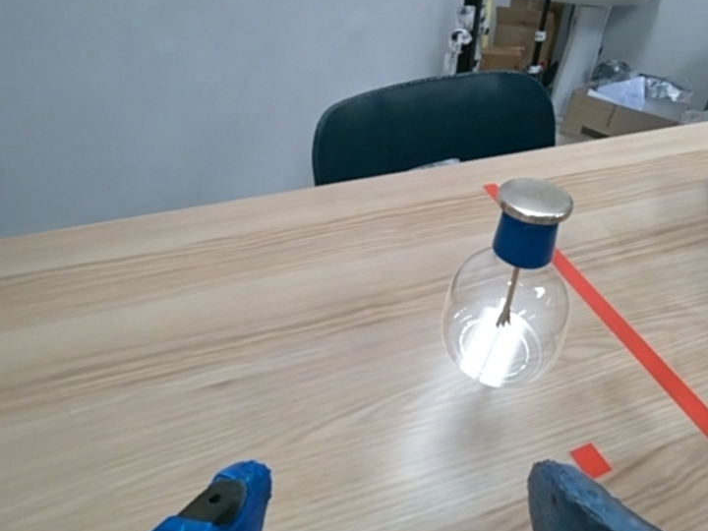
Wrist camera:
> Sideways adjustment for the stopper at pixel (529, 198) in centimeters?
Looks like 9.2 centimetres right.
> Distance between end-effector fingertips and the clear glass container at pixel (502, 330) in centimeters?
About 20.1 centimetres from the clear glass container.
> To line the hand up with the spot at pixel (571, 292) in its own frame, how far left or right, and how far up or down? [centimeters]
The gripper should go 18.6 centimetres right and 12.6 centimetres down.
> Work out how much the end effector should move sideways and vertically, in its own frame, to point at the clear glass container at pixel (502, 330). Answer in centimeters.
Shift 8.1 centimetres right and 8.4 centimetres down.
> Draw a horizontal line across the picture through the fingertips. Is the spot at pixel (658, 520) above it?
No.
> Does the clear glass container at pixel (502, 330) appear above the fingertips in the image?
Yes.
